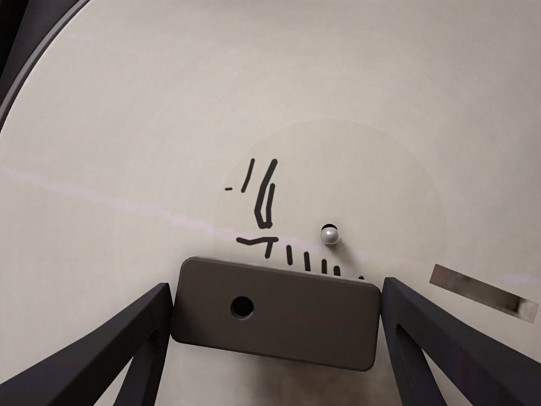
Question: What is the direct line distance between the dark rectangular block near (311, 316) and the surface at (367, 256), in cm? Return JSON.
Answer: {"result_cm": 4.3}

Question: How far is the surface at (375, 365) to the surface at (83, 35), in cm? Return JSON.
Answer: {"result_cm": 19.0}

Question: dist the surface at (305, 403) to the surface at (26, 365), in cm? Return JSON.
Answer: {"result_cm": 11.5}

